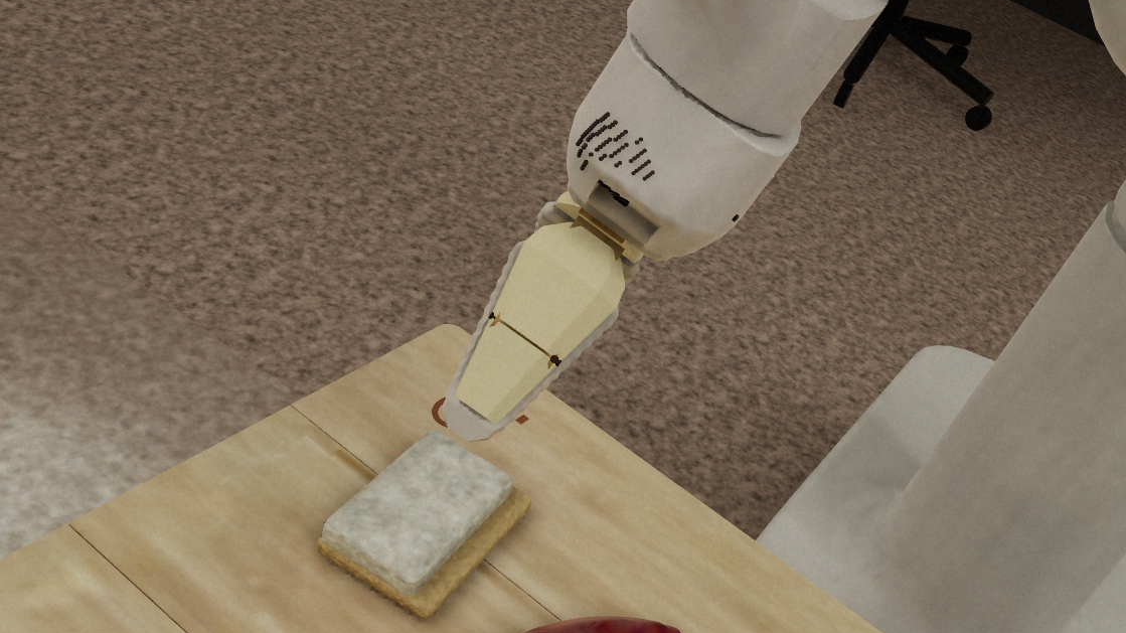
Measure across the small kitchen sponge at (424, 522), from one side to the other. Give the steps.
Real span ≈ 7.9 cm
Opposite edges: (375, 477), (474, 568)
Span in the image = sqrt((474 - 375)^2 + (568 - 477)^2) = 134 px
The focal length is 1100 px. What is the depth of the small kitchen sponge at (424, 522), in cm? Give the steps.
Distance = focal length * real span / span in the image = 1100 * 7.9 / 134 = 64.9 cm
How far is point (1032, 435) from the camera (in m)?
0.812
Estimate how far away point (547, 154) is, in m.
1.946
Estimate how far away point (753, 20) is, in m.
0.380
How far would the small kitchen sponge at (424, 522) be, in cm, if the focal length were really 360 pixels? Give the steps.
Distance = focal length * real span / span in the image = 360 * 7.9 / 134 = 21.2 cm
